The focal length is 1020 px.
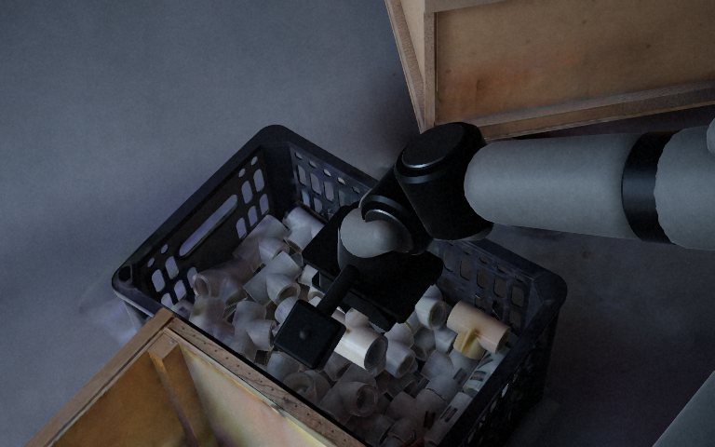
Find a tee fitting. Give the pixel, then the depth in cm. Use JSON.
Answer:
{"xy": [282, 269], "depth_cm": 112.9}

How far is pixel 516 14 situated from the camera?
1112mm

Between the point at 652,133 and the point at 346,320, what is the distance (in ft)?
1.282

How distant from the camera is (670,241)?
0.558m

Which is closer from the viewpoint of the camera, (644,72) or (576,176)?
(576,176)

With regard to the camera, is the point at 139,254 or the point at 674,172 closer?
the point at 674,172

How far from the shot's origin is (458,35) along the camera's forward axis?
112.4cm

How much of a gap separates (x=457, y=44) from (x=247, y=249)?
13.03 inches

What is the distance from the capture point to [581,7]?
3.674ft

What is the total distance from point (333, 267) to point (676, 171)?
351mm

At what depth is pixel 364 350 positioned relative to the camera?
34.09 inches

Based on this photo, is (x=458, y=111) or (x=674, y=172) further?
(x=458, y=111)

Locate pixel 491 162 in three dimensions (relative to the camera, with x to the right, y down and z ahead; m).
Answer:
(0.083, -0.038, 0.633)

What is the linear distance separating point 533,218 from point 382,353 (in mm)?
310

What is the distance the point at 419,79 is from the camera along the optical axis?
4.199ft

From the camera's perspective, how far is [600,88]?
123.2 centimetres

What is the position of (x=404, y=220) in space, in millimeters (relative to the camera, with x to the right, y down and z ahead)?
(33, -2, 710)

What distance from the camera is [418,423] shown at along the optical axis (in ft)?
3.443
